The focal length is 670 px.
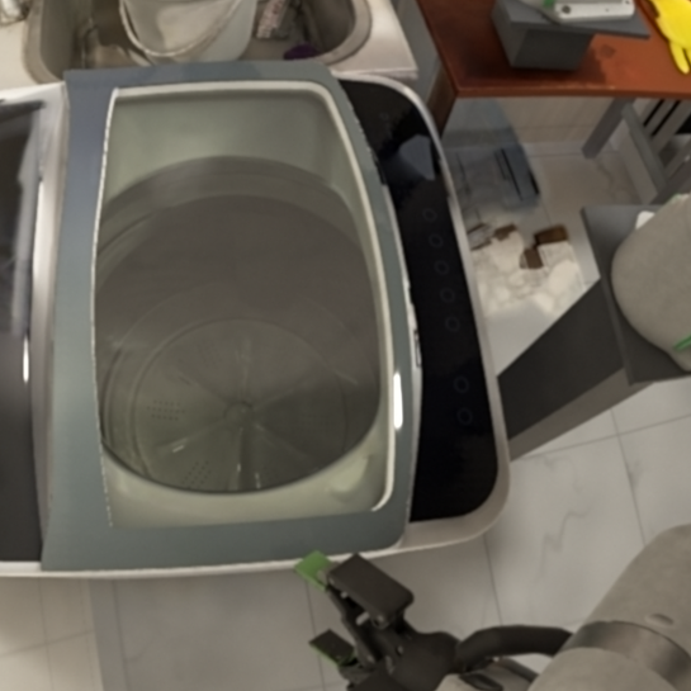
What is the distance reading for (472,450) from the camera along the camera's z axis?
689mm

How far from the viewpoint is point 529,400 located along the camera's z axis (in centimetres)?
103.5

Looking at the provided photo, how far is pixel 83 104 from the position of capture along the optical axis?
0.725 meters

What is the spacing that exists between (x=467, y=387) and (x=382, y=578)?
316mm

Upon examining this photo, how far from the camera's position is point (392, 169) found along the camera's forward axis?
0.791 meters

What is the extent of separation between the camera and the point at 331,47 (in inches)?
43.18

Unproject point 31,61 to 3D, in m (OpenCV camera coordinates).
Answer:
(-0.464, -0.426, 0.854)

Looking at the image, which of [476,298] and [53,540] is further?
[476,298]

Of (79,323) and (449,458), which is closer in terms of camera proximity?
(79,323)

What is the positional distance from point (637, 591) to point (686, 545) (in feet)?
0.136

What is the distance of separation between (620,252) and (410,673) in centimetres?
48.9

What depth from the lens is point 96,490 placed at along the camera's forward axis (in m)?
0.579

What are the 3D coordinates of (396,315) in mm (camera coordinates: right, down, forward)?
(53, -31, 690)

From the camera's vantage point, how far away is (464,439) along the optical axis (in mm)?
691

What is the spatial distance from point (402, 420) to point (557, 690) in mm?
388

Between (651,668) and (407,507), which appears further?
(407,507)

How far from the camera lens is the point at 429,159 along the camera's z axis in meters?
0.816
